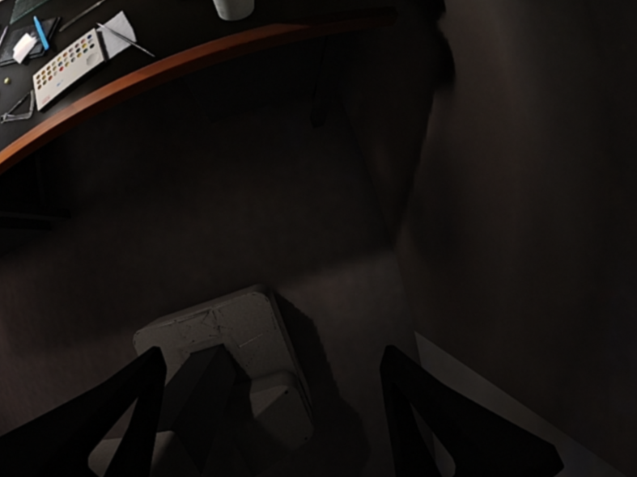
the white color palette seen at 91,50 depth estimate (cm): 35.8
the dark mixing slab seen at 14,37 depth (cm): 32.8
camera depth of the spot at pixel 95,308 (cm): 108.0
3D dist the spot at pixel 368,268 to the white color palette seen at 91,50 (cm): 112.1
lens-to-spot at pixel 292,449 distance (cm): 78.1
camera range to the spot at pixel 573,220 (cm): 36.0
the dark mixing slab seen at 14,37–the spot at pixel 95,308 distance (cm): 111.1
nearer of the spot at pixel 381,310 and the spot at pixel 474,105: spot at pixel 474,105
